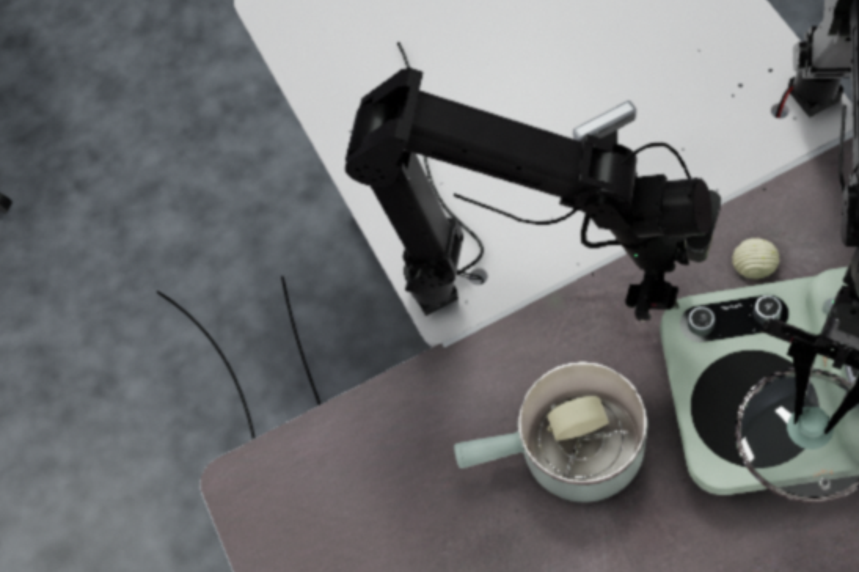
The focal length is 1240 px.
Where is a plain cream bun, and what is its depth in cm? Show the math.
Position in the image: (566, 415)
Opposite edges: (548, 427), (604, 408)
Apparent size = √((604 - 548)² + (427 - 408)²) = 59 px
Physical size ≈ 7.5 cm
Distance from the camera = focal length × physical size / apparent size = 1240 × 7.5 / 59 = 157.6 cm
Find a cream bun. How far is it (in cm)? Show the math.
Position in the image: (756, 253)
Opposite edges: (731, 258), (778, 258)
Apparent size = 778 - 731 = 47 px
Physical size ≈ 6.0 cm
Distance from the camera = focal length × physical size / apparent size = 1240 × 6.0 / 47 = 158.3 cm
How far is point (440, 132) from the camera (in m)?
1.282
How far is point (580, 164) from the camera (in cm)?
131.4
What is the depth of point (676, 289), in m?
1.457
